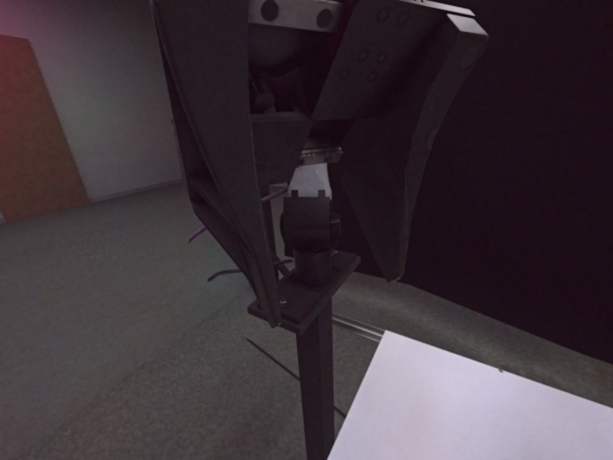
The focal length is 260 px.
Let me know whether the surface at x=266, y=299 is farther from the camera than 20 cm. Answer: No
Give me the depth of the surface at x=524, y=282. (Unit: cm) No need to be exact. Reply in plain English. Answer: Its depth is about 91 cm.
The surface at x=528, y=194 to the surface at x=266, y=299, how far in cm? No need to be exact. Reply in plain English. Answer: roughly 101 cm
Say the depth of the surface at x=495, y=126. (Unit: cm) No need to be exact. Reply in plain English. Answer: I'd say 80 cm.
Which one's further back, the surface at x=44, y=396 or the surface at x=528, y=194? Reply in plain English. Answer: The surface at x=44, y=396 is further.
What is the Euclidean distance between the surface at x=272, y=6 and the surface at x=524, y=282 in cm? No need to be exact. Reply in plain English. Answer: It comes to 115 cm.
